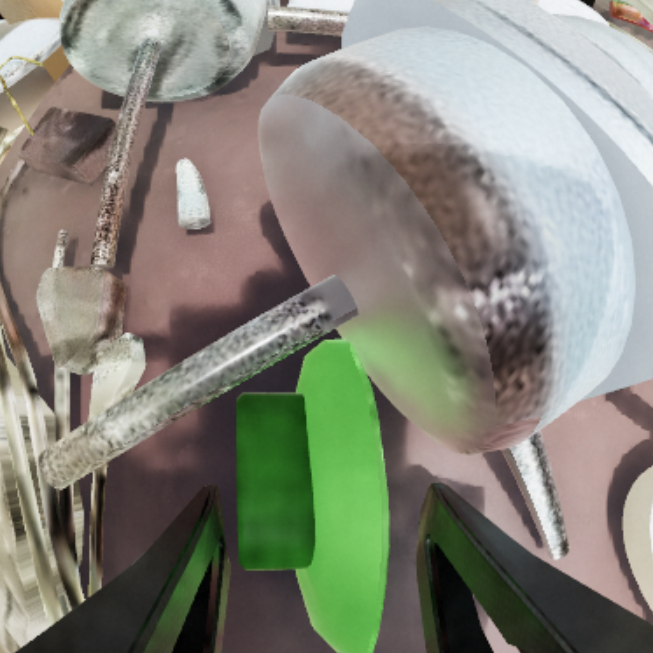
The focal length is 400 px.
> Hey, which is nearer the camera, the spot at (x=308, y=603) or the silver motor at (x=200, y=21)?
the spot at (x=308, y=603)
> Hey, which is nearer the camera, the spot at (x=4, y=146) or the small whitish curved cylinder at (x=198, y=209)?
the small whitish curved cylinder at (x=198, y=209)
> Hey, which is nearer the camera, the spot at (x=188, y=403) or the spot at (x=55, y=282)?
the spot at (x=188, y=403)
